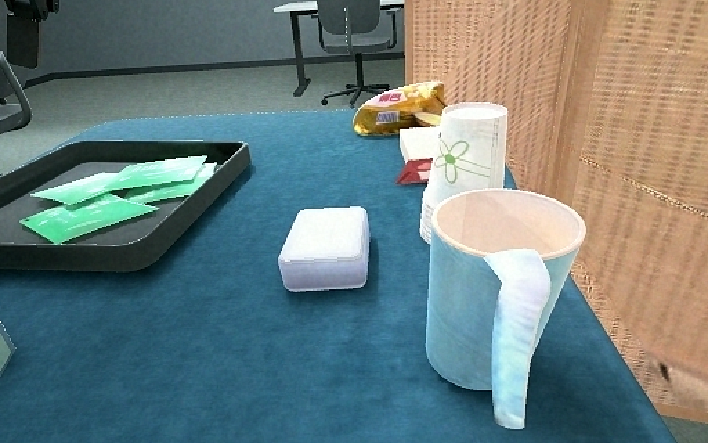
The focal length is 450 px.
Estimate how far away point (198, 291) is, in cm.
37.2
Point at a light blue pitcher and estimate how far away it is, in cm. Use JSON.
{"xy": [470, 338], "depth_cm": 24.5}
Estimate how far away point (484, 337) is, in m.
0.241
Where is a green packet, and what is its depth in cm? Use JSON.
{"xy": [67, 224], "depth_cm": 47.4}
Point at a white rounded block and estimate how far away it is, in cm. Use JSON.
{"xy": [314, 233], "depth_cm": 38.2}
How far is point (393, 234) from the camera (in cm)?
43.2
